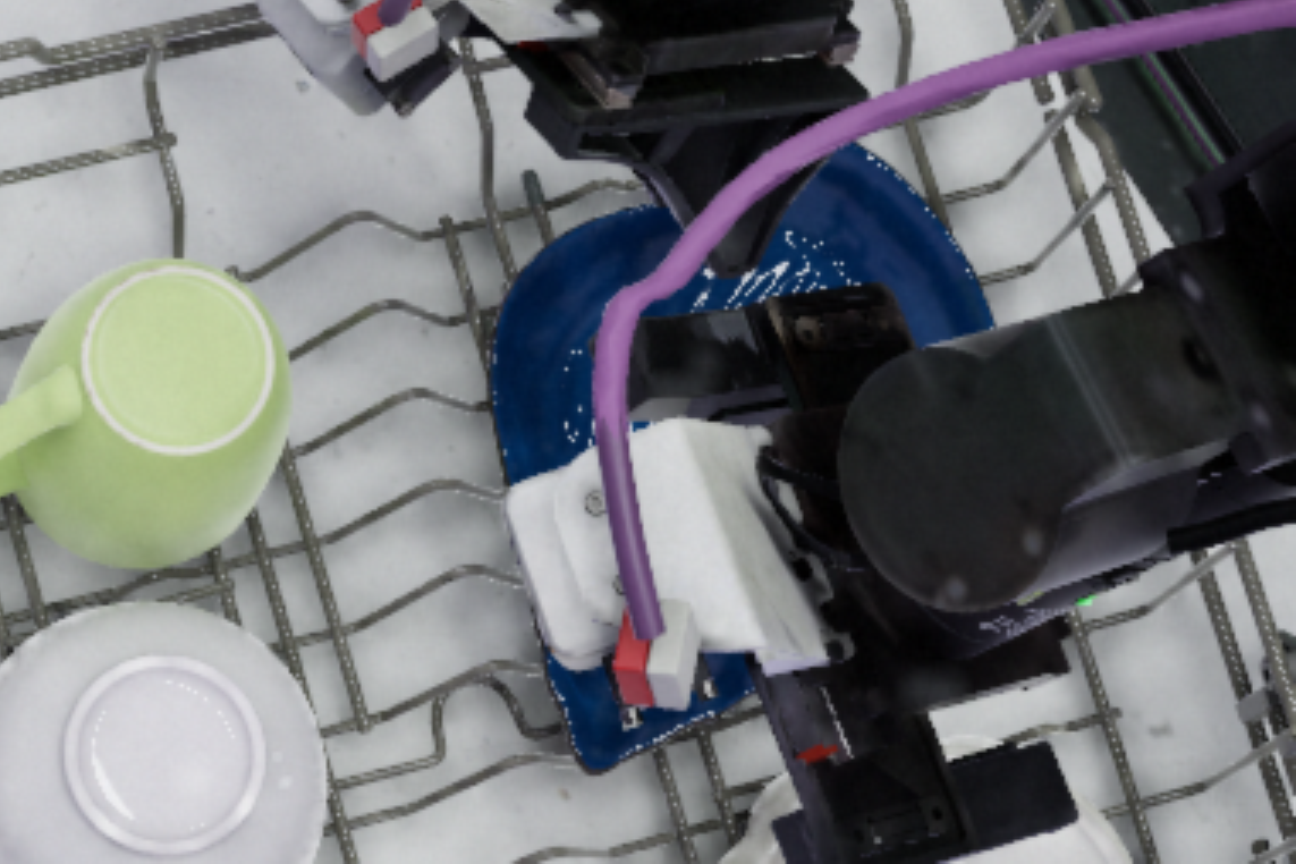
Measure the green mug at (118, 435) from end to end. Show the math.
True size ≈ 8.6 cm
Endpoints: (27, 350), (226, 537)
Apparent size = √((226 - 27)² + (537 - 350)²) = 273 px
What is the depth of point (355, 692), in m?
1.418
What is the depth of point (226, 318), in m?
1.333
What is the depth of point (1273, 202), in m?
0.985
